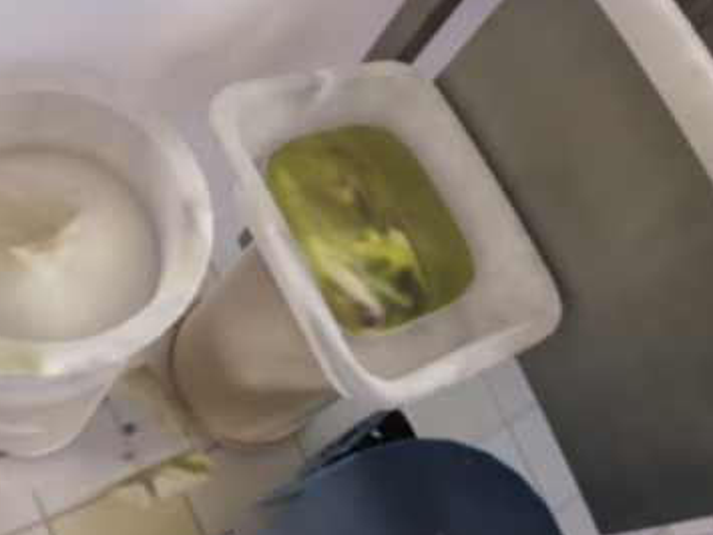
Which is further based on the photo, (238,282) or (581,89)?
(238,282)

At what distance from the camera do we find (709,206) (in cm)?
56.2

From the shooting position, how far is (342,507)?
2.696ft

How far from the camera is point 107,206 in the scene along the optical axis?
621 millimetres

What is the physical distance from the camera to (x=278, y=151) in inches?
27.16

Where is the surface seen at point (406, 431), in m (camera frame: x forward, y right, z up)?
(1.015, 0.077, -0.240)

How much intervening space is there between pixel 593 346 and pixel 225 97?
44.8 cm

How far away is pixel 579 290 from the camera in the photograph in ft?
2.315

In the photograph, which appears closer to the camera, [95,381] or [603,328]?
[95,381]

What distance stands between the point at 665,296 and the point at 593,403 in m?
0.162

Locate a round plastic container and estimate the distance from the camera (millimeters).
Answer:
(21,320), 539 millimeters

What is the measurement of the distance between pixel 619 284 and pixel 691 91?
0.776ft

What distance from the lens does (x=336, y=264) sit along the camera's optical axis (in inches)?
25.72

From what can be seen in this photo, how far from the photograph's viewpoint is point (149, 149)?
587 millimetres

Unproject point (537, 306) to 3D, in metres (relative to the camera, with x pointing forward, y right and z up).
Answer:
(0.709, 0.187, -0.039)

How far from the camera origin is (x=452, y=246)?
0.725 metres

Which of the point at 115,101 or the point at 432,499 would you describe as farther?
the point at 432,499

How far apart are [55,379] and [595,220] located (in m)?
0.518
